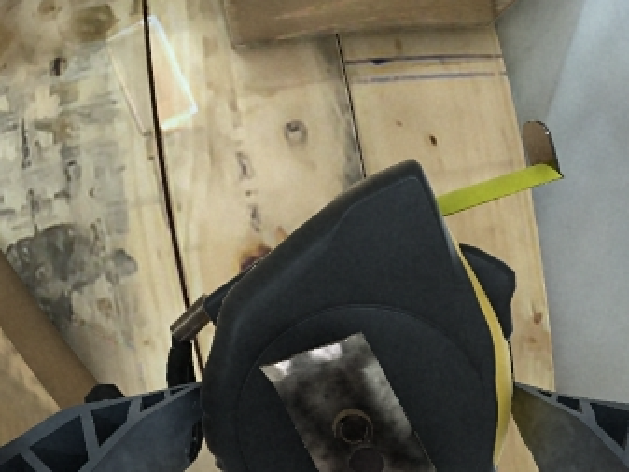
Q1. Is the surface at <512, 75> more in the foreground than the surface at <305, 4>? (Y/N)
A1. N

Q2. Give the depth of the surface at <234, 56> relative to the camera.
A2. ~0.269 m

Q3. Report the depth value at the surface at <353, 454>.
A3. ~0.088 m

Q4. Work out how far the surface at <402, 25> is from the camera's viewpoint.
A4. ~0.279 m

